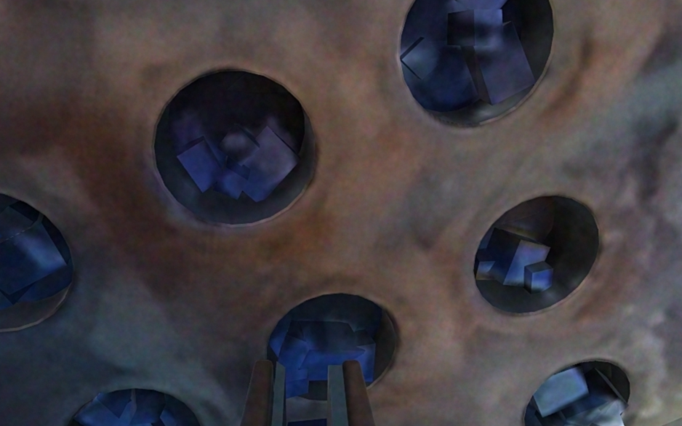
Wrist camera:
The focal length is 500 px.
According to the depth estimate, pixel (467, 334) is 136 millimeters from the camera.
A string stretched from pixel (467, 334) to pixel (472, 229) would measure 31 millimeters.
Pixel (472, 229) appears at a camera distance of 123 millimeters.
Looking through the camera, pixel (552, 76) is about 111 millimeters away.
